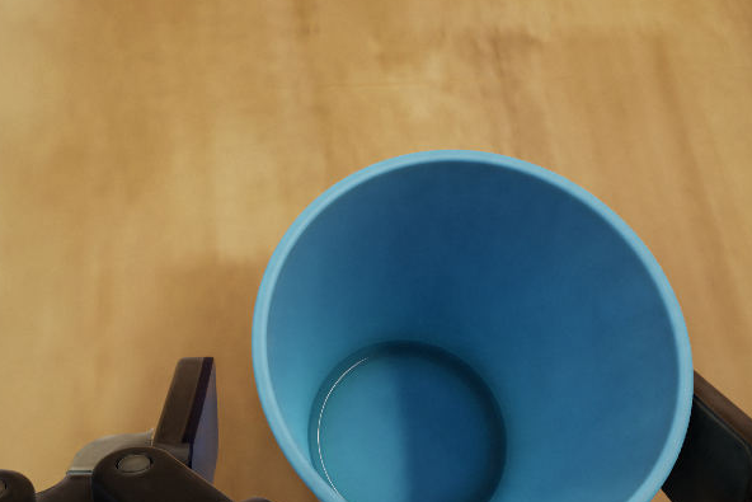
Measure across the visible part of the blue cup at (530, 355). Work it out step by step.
Physical size ≈ 7.8 cm
Edge pixels: (251, 355), (692, 355)
Size in pixels = 692 - 251 = 441 px
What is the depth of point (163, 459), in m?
0.11
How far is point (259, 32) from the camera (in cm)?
26.9
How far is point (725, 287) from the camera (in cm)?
23.8
